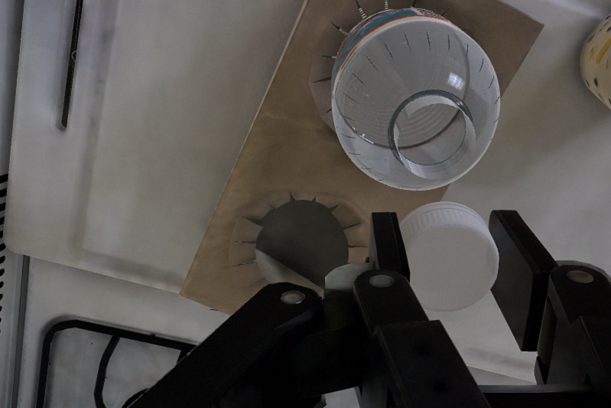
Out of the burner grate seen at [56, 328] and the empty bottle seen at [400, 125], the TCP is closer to the empty bottle.
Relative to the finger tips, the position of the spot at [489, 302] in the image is lower.
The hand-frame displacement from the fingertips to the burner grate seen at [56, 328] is 25.3 cm left, 20.5 cm down and 26.7 cm forward.
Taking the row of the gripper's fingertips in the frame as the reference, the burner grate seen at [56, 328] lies below it.
